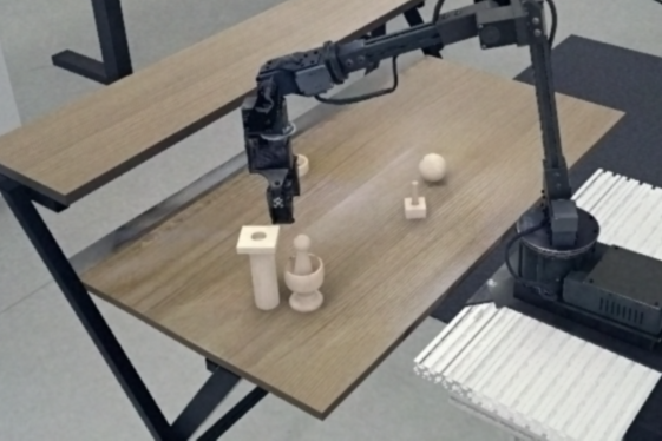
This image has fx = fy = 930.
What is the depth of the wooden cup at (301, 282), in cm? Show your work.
Real span: about 4.3 cm
Edge pixels: (285, 282), (322, 282)
Span in pixels = 322 - 285 = 37 px
Distance = focal length * real span / span in pixels = 930 * 4.3 / 37 = 108.1 cm
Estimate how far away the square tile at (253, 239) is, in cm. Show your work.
Real span: about 4.6 cm
Edge pixels: (238, 239), (278, 239)
Span in pixels = 278 - 238 = 40 px
Distance = focal length * real span / span in pixels = 930 * 4.6 / 40 = 107.0 cm
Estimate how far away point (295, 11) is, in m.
1.58
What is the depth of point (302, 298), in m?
1.13
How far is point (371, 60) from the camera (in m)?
0.99
